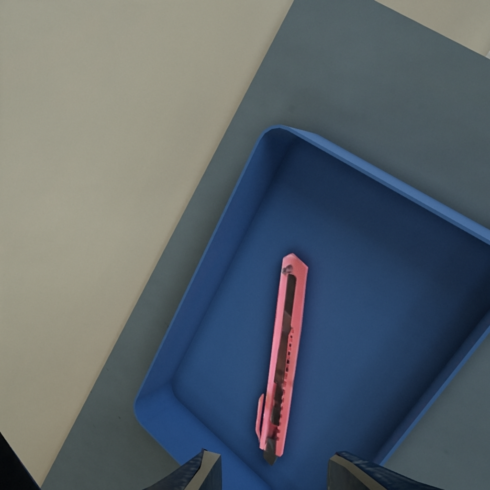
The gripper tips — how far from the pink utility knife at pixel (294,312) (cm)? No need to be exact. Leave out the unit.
15
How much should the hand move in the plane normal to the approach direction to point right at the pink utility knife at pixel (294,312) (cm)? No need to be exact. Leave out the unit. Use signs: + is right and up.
[2, -5]
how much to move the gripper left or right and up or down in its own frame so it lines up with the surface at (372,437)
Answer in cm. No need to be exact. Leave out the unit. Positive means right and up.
[6, -11]
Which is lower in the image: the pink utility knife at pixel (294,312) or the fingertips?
the fingertips
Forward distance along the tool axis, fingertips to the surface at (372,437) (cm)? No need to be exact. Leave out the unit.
10
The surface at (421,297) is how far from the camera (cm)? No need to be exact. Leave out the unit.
23
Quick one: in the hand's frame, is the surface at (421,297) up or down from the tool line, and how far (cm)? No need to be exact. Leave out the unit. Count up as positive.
-3
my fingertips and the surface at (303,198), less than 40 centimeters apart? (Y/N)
Y
